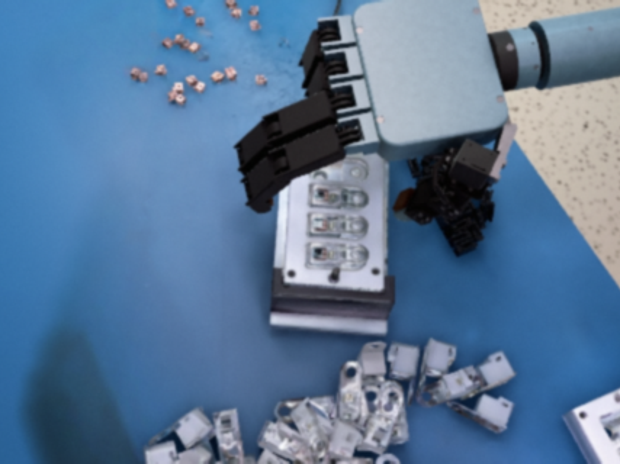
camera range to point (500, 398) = 63.0cm
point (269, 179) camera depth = 57.7cm
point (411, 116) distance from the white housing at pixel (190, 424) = 27.3cm
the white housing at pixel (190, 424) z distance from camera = 60.4cm
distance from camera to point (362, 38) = 56.2cm
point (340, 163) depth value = 67.2cm
